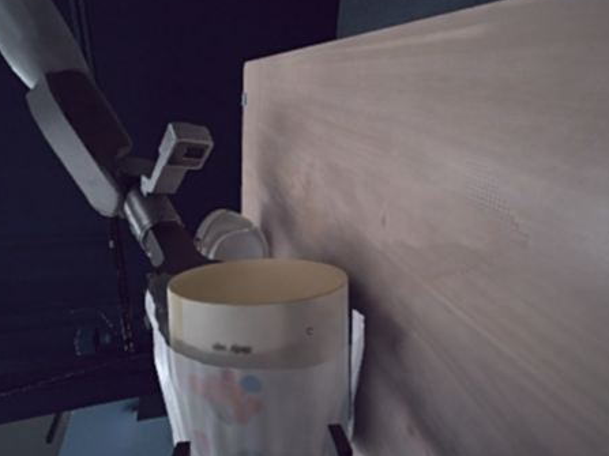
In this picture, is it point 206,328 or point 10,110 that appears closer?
point 206,328

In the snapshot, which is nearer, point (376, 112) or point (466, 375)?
point (466, 375)

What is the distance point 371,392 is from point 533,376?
126 mm

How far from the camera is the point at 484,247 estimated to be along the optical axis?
0.451 feet

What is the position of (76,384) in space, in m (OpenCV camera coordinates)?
(-1.094, 0.750, 1.485)

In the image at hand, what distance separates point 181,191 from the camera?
1.573 metres

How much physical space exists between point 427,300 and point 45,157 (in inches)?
68.50

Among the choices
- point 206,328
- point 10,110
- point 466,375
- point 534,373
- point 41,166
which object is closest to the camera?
point 534,373

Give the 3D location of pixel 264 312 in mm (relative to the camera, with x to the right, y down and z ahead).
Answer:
(-23, 47, 183)

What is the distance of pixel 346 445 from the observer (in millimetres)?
165

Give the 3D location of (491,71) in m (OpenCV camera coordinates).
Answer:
(0.067, -0.058, 0.131)

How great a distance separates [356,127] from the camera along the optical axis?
9.05 inches

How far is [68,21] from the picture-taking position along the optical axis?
1207 millimetres

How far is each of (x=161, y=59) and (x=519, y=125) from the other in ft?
5.206

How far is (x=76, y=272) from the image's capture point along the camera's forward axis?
1608 millimetres

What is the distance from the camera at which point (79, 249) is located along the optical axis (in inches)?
61.82

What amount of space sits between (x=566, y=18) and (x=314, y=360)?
0.182 metres

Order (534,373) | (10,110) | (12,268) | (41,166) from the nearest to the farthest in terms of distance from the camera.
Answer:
(534,373) < (10,110) < (41,166) < (12,268)

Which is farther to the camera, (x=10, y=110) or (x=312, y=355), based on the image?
(x=10, y=110)

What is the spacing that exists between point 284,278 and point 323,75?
17.0 cm

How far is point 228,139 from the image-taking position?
154.3cm

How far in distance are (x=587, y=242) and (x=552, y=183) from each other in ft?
0.067

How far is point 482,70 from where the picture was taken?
134 mm
